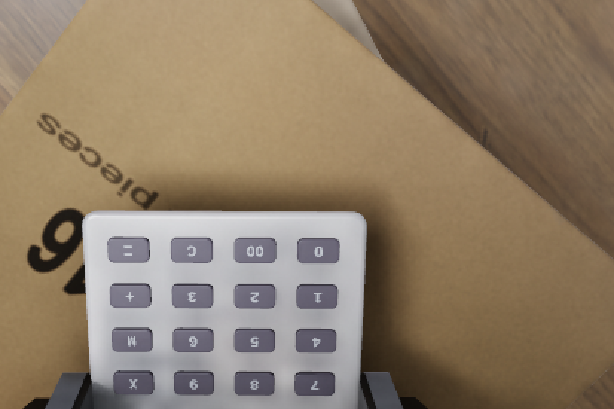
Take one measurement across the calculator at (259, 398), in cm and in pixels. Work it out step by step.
True span: about 5.3 cm
Opposite edges: (93, 398), (357, 398)
Span in the image = 357 - 93 = 264 px
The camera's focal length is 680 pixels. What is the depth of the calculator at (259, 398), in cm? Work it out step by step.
Depth = focal length * true span / span in the image = 680 * 5.3 / 264 = 13.7 cm
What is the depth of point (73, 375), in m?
0.138
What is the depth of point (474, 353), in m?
0.164
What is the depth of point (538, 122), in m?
0.354
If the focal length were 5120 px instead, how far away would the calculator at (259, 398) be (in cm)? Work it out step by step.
Depth = focal length * true span / span in the image = 5120 * 5.3 / 264 = 102.8 cm
